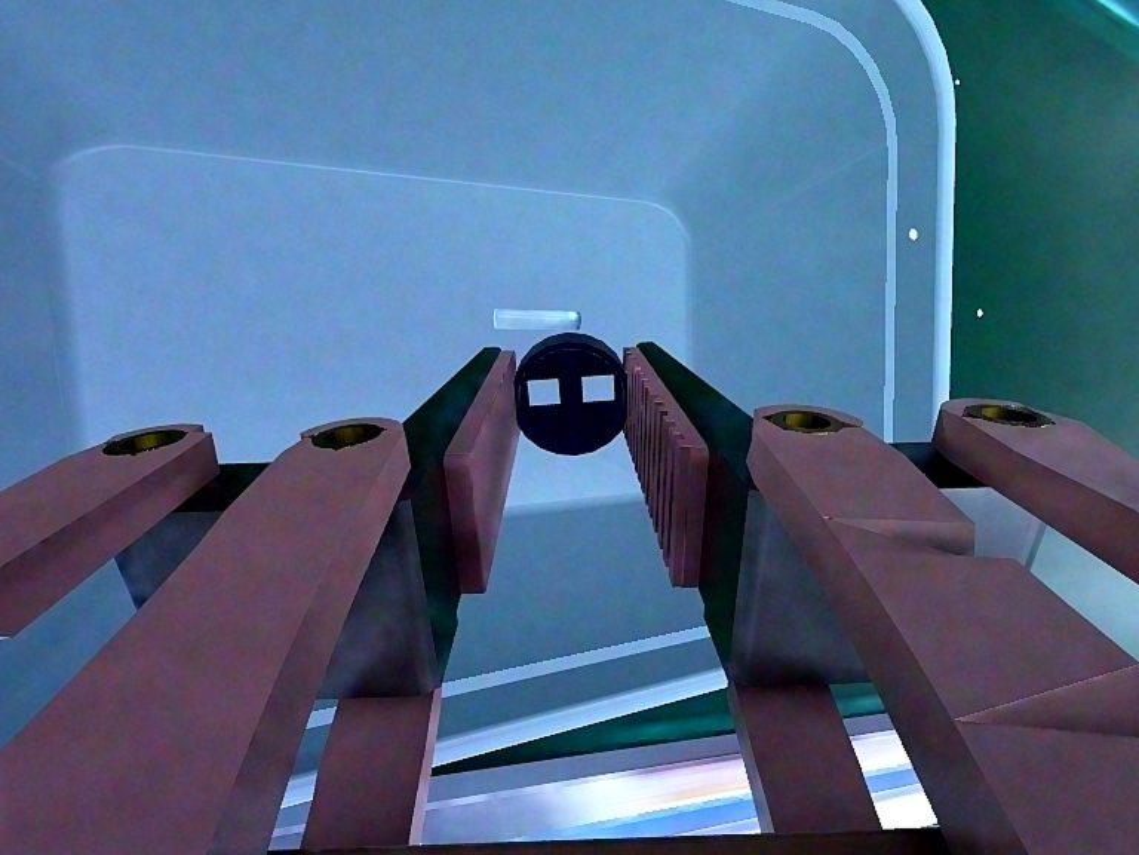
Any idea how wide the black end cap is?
2.4 centimeters
